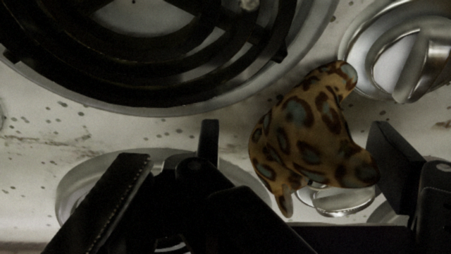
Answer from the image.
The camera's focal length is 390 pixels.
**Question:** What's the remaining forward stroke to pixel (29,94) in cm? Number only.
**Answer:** 0.7

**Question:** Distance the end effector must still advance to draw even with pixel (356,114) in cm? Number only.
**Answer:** 1.3

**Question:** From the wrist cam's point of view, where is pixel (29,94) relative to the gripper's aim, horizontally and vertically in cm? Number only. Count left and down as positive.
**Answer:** [11.5, -1.6]

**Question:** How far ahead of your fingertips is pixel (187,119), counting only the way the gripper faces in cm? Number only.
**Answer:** 1.4

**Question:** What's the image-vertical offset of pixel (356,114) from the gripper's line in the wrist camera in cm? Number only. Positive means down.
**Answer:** -0.3

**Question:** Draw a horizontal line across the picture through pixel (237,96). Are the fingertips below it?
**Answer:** yes

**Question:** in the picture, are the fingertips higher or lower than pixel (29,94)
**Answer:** lower

